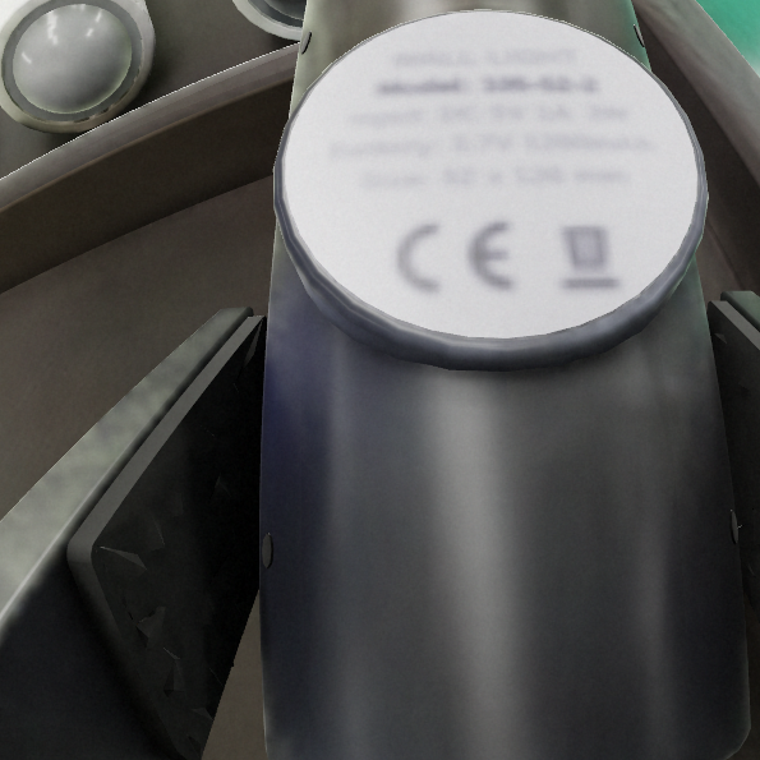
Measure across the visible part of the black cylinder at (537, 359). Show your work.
Real span ≈ 4.1 cm
Endpoints: (264, 374), (712, 351)
Span in pixels = √((712 − 264)² + (374 − 351)²) = 449 px
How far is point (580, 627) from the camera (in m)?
0.044
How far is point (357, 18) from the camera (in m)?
0.065
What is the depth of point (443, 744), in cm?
4.2
